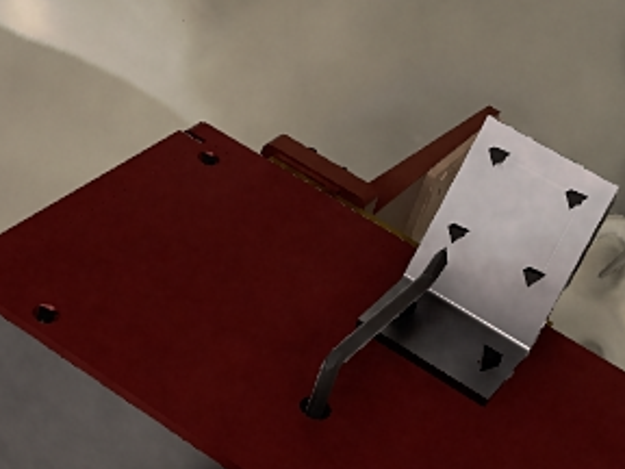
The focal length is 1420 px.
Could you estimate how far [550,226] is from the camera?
253 millimetres

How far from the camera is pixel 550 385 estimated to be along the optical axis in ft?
0.834

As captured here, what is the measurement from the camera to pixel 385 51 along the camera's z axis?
1.404 ft

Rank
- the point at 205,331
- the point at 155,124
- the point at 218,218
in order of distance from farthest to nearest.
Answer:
the point at 155,124 → the point at 218,218 → the point at 205,331

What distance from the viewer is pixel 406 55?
426 millimetres

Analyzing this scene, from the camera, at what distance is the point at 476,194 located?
0.847 feet

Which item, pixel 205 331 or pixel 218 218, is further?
pixel 218 218

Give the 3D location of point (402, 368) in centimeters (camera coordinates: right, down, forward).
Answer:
(1.6, 2.3, 24.7)

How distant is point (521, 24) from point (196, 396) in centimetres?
22.5

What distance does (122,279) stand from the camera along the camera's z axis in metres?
0.247

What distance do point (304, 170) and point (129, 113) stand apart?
164 mm

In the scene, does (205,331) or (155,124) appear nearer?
(205,331)

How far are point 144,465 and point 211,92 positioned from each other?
0.224 m

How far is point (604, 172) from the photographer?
40.5cm

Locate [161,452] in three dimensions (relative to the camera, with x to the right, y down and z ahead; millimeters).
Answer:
(-24, 34, 228)

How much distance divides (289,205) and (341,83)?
15.9cm

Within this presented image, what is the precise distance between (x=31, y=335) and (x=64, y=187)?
21.8 cm

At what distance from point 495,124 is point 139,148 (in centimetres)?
20.6

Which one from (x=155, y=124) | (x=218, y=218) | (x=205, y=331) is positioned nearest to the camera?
(x=205, y=331)

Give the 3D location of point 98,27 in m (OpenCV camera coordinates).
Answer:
(-0.068, -0.066, 0.453)

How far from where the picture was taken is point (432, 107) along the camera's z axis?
16.58 inches

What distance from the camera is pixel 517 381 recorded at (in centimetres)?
25.3
